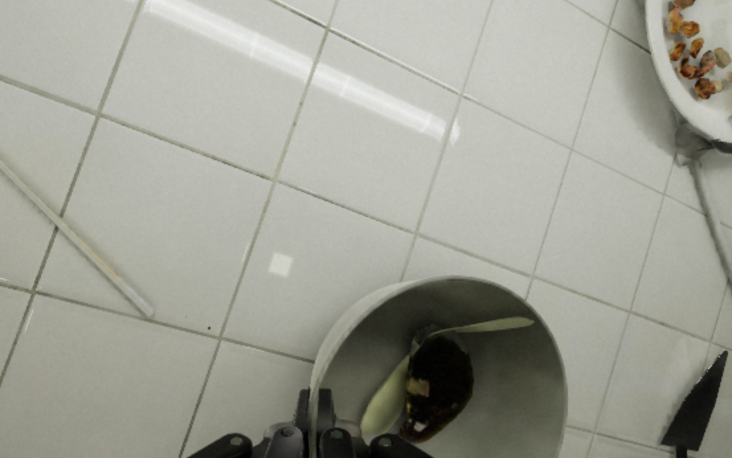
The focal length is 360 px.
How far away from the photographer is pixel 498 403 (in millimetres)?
240

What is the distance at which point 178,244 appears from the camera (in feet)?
0.72

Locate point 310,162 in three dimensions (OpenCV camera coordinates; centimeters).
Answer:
(-4.1, -4.6, 24.7)

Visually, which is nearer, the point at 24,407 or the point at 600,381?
the point at 24,407

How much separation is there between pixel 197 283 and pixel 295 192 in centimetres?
8.8

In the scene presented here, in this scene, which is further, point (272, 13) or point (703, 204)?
point (703, 204)

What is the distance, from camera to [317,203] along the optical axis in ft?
0.82

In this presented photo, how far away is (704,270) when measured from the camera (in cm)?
38.4

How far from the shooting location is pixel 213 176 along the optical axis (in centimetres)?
22.5

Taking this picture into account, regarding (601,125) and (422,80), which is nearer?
(422,80)

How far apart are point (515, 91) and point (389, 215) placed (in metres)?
0.14

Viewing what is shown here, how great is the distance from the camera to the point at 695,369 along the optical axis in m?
0.38

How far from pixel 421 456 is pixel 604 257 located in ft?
0.94

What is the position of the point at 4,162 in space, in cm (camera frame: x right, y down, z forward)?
(-20.7, -3.8, 18.5)

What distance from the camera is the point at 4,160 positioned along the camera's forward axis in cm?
18.5

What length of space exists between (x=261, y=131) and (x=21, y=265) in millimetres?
162

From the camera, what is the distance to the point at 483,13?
0.956ft
